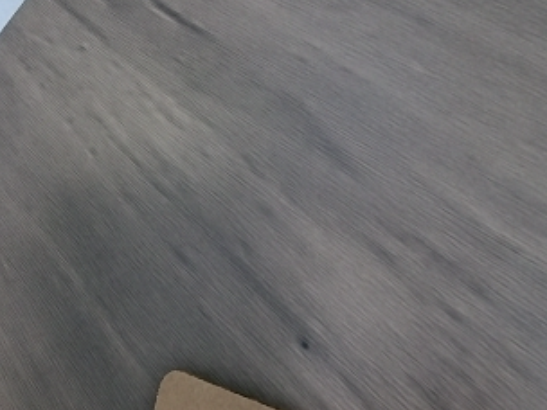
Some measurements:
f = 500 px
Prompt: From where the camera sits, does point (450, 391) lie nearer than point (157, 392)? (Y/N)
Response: Y

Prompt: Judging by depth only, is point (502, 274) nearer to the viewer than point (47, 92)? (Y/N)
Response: Y

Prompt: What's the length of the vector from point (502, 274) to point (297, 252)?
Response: about 0.053 meters

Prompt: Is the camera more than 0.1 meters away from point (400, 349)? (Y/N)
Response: Y

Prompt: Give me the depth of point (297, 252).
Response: about 0.156 meters

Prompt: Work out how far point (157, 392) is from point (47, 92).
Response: about 0.130 meters

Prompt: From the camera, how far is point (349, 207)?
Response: about 0.153 meters

